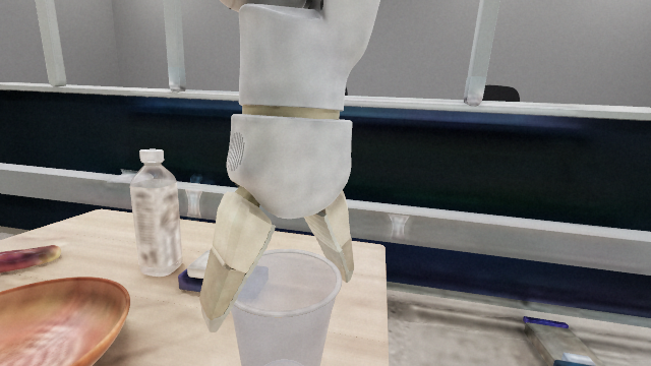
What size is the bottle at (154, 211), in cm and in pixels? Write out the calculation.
True size: about 20.0 cm
Edges: (151, 161), (160, 276)
Apparent size = sqrt((160 - 151)^2 + (276 - 161)^2) = 115 px
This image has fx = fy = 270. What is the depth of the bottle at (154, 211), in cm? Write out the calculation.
Depth = focal length * true size / apparent size = 270 * 20.0 / 115 = 47.0 cm
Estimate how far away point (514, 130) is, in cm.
104.6
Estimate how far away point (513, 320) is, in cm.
109.5
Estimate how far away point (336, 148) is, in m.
0.20
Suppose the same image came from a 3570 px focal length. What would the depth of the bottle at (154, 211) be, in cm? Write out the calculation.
Depth = focal length * true size / apparent size = 3570 * 20.0 / 115 = 620.9 cm
